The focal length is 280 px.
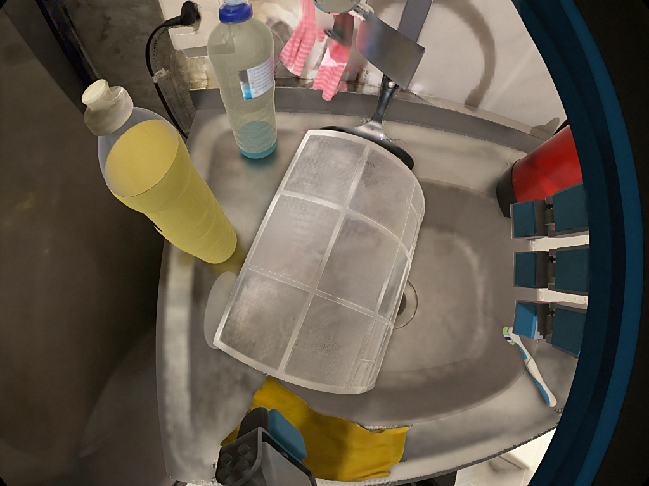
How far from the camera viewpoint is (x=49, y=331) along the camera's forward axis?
171 mm

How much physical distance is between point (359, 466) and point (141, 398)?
35.2cm

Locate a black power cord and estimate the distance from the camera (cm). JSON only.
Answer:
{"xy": [173, 21], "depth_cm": 20.3}

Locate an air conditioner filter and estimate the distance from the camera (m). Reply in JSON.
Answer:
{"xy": [301, 274], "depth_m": 0.291}

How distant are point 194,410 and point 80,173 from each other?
1.023 feet

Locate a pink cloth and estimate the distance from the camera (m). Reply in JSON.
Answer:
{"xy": [336, 56], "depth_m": 0.225}

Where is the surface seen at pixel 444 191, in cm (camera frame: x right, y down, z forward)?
(18.5, -8.0, 39.3)

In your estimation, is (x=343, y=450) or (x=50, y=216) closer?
(x=50, y=216)

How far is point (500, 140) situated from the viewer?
405 millimetres

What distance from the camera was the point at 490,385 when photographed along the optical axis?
33.4 cm

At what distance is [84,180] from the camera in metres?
0.232

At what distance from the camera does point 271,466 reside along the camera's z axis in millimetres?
64

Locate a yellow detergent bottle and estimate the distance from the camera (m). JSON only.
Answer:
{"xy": [173, 202], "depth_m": 0.160}

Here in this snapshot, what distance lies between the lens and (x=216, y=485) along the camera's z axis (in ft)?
0.756

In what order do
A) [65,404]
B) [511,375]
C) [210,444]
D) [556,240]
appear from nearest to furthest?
[65,404]
[210,444]
[511,375]
[556,240]

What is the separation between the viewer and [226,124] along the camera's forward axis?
0.365 metres

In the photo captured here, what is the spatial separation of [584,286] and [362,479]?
1.069 feet

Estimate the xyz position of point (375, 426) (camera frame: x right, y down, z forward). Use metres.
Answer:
(0.062, 0.224, 0.282)

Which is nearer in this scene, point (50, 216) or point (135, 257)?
point (50, 216)

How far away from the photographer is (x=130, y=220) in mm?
345

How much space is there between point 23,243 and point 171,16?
0.288m
